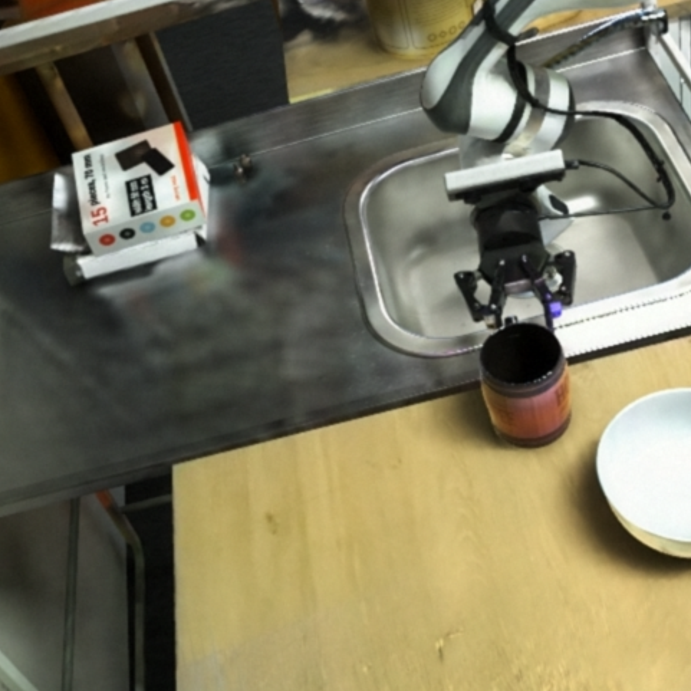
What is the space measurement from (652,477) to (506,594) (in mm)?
192

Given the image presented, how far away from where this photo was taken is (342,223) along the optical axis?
61.20 inches

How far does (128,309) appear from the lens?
5.048 ft

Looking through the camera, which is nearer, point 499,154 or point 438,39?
point 499,154

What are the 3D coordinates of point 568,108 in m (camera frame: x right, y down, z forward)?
(0.258, -0.275, 1.314)

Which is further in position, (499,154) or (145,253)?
(145,253)

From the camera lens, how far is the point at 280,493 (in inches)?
50.09

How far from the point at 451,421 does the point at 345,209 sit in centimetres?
41.2

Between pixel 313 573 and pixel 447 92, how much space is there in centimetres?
54.6

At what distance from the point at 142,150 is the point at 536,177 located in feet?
1.993

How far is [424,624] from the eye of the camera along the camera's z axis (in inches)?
44.48

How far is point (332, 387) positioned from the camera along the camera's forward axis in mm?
1364

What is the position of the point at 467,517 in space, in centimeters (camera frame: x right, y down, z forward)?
(12.7, 17.8, 119.7)

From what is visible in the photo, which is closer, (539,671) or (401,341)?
(539,671)

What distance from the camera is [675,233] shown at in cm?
153.4

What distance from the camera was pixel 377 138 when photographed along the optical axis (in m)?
1.661

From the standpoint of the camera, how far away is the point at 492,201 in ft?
4.324
